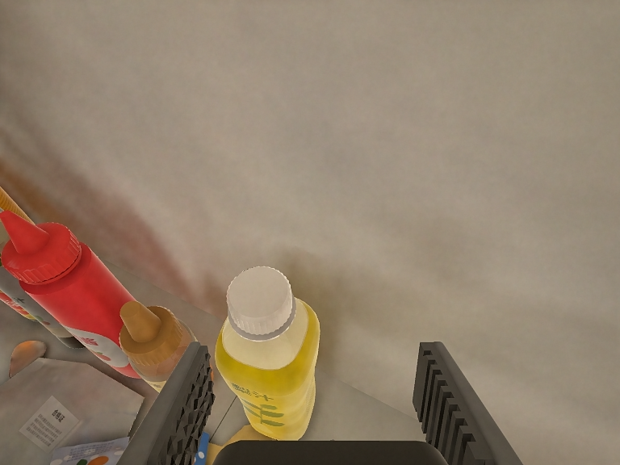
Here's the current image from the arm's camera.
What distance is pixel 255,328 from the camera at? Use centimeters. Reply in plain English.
That's 15.6 centimetres.
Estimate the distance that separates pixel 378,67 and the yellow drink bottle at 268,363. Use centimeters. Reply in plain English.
About 14.2 centimetres, straight-line.
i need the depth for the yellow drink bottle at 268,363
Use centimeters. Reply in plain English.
That's 17.4 centimetres.
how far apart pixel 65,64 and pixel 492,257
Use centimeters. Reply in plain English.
~23.4 centimetres
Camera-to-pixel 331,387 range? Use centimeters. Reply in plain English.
About 33.5 centimetres.
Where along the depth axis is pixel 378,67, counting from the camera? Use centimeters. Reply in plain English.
Close to 11.0 centimetres.
